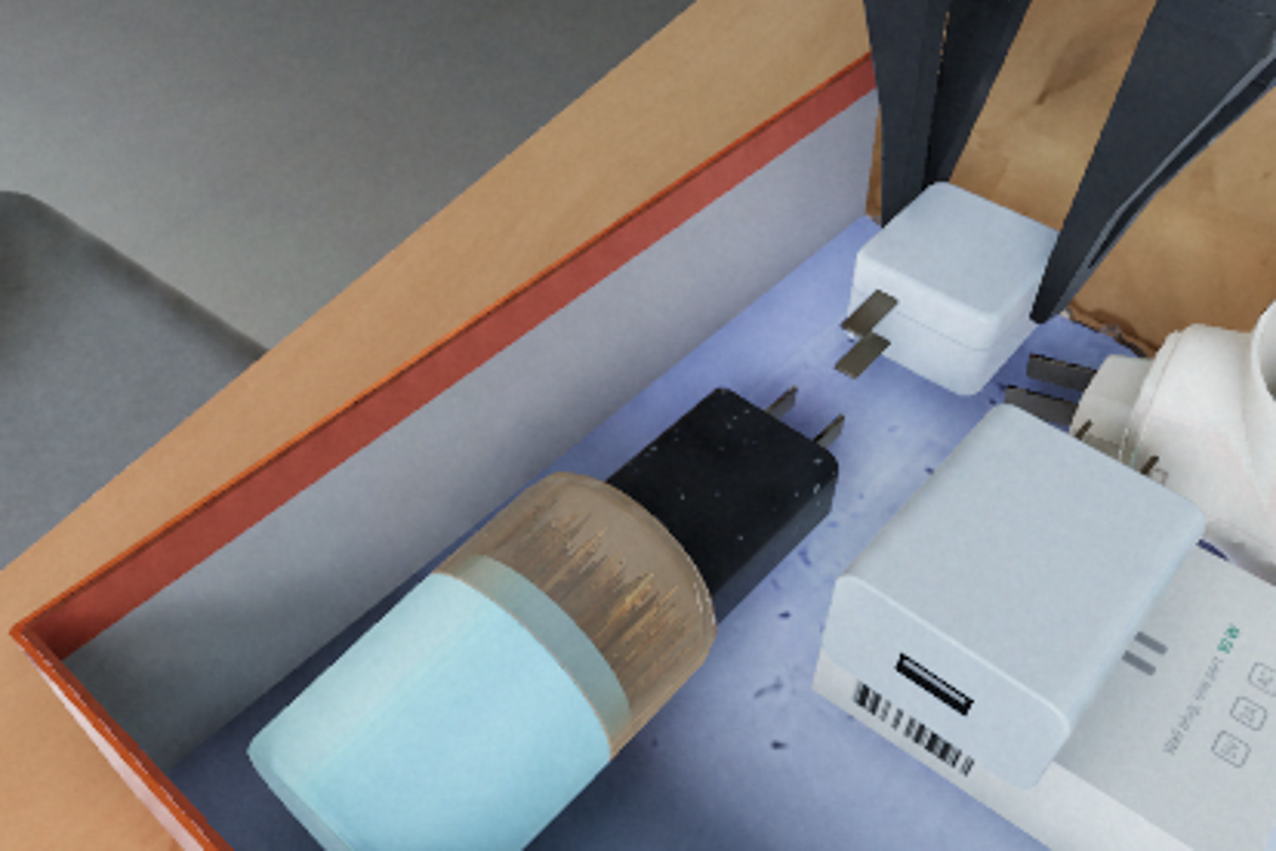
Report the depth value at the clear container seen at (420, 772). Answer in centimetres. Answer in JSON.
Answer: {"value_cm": 15.1}
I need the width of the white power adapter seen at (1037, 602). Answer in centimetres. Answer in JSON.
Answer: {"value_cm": 3.8}
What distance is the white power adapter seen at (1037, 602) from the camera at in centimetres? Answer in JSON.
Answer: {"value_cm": 15.9}
